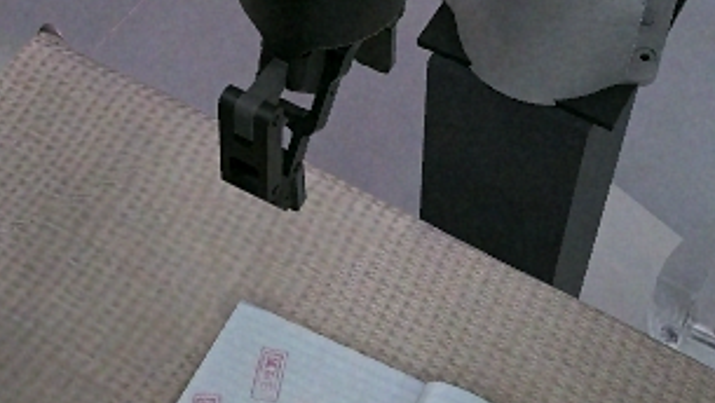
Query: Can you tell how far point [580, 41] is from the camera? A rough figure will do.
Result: Somewhere near 95 cm.
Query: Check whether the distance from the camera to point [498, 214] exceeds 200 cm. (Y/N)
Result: N.
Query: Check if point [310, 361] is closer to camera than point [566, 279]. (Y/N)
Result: Y.
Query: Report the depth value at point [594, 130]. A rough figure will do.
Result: Roughly 100 cm.
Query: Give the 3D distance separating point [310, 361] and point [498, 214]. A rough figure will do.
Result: That's roughly 33 cm.
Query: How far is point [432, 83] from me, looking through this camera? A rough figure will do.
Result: Roughly 104 cm.
